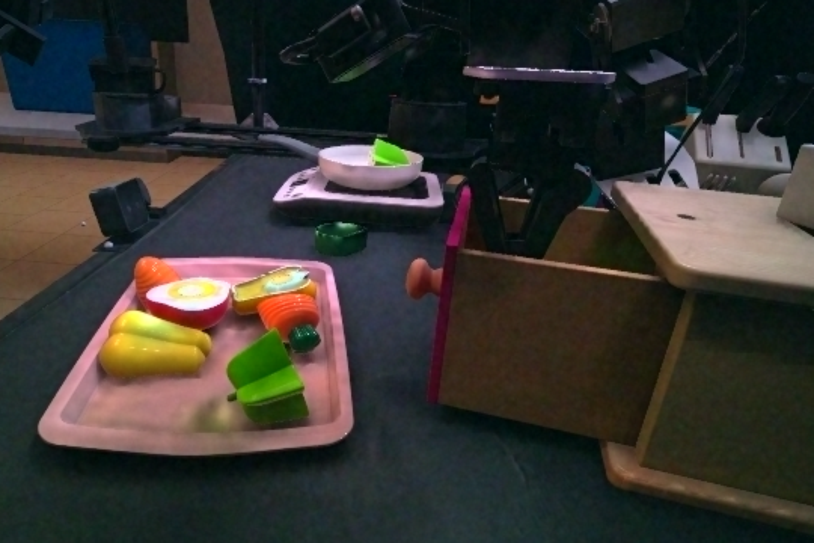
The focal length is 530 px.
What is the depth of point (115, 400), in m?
0.28
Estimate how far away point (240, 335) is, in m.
0.34
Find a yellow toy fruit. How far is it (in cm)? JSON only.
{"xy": [157, 341], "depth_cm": 29.9}
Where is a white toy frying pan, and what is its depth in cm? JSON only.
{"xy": [351, 159], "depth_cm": 64.4}
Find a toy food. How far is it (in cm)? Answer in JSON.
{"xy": [293, 308], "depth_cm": 31.9}
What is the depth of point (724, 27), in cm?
81.6
